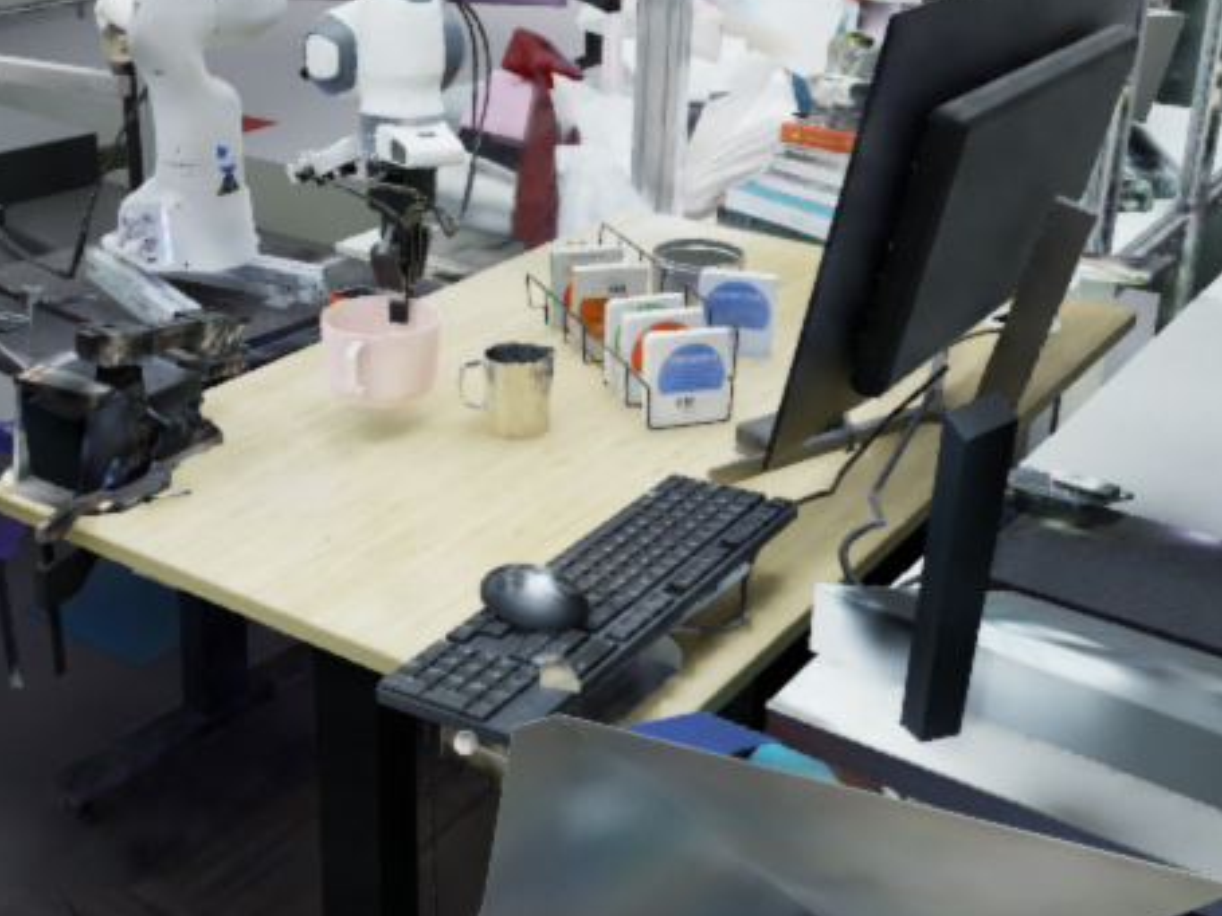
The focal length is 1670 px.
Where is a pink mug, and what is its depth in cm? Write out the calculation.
Location: (396, 372)
Endpoints: (322, 351), (440, 351)
Apparent span = 440 − 322 = 118 px
Real span ≈ 12.2 cm
Distance from the camera = focal length × real span ÷ apparent span = 1670 × 12.2 ÷ 118 = 172.7 cm
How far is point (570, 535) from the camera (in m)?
1.555
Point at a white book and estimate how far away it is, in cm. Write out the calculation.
Location: (670, 358)
Endpoints: (686, 330), (686, 424)
Apparent span = 424 − 330 = 94 px
Real span ≈ 10.4 cm
Distance from the camera = focal length × real span ÷ apparent span = 1670 × 10.4 ÷ 94 = 184.8 cm
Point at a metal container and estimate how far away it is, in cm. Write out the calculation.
Location: (530, 404)
Endpoints: (501, 437), (508, 341)
Apparent span = √((508 − 501)² + (437 − 341)²) = 96 px
Real span ≈ 10.8 cm
Distance from the camera = focal length × real span ÷ apparent span = 1670 × 10.8 ÷ 96 = 187.9 cm
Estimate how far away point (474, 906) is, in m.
2.200
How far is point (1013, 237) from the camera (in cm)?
170.0
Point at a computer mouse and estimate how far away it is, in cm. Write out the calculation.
Location: (522, 600)
Endpoints: (481, 582), (590, 610)
Apparent span = √((590 − 481)² + (610 − 582)²) = 113 px
Real span ≈ 8.8 cm
Distance from the camera = focal length × real span ÷ apparent span = 1670 × 8.8 ÷ 113 = 130.1 cm
